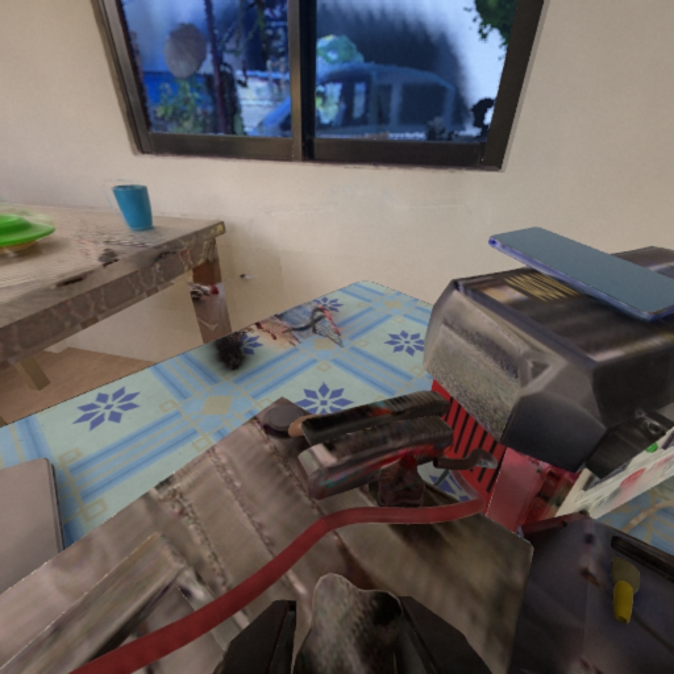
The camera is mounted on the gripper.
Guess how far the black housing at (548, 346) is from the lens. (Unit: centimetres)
Maybe 20.7 cm.
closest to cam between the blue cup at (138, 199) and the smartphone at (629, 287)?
The smartphone is closer to the camera.
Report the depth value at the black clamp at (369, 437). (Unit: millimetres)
Close to 128 mm.
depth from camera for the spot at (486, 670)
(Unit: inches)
It's 1.7 in away.
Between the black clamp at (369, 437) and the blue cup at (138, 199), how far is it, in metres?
Estimated: 1.096 m.
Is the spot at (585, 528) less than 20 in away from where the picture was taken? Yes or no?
yes
